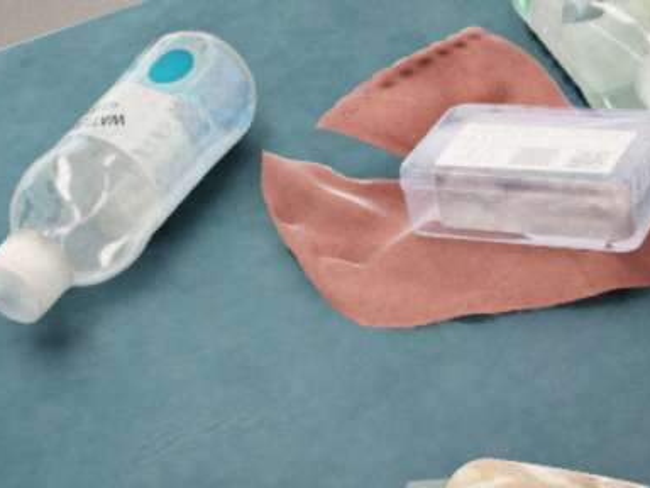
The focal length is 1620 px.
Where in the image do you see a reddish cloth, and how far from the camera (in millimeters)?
(302,197), 652 millimeters

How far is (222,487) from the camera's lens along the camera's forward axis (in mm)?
555

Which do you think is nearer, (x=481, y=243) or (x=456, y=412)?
(x=456, y=412)

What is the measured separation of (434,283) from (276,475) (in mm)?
100

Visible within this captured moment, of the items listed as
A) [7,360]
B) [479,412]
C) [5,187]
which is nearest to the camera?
[479,412]

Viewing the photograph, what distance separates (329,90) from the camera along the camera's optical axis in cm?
73.8

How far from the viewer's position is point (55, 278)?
621 millimetres

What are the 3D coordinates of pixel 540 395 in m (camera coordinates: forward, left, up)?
(0.552, -0.073, -0.052)

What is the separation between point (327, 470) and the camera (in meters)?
0.549

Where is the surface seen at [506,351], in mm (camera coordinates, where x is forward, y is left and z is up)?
(573, -64, -38)

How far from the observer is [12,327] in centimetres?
65.6

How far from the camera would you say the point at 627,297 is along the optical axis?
22.83 inches

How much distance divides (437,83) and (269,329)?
0.120 metres

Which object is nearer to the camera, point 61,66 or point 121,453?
point 121,453

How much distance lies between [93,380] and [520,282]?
16.6 cm

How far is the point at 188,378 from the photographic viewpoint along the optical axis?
60.4 centimetres

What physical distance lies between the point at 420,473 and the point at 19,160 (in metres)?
0.303

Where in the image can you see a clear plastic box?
(495, 180)

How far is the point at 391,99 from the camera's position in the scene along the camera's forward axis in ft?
2.082
